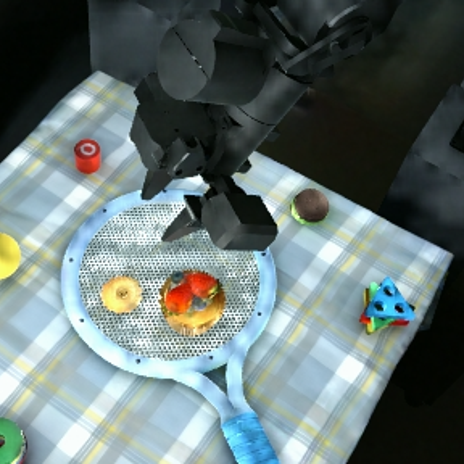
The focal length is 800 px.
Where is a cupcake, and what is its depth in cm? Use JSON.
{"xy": [190, 289], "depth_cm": 78.0}
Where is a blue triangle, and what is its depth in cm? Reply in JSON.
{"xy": [390, 303], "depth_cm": 83.8}
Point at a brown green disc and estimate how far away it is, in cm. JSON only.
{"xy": [313, 203], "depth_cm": 91.8}
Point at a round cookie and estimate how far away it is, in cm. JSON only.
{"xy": [116, 294], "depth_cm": 83.1}
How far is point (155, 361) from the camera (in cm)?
79.5
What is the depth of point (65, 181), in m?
0.916
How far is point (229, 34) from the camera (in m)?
0.554
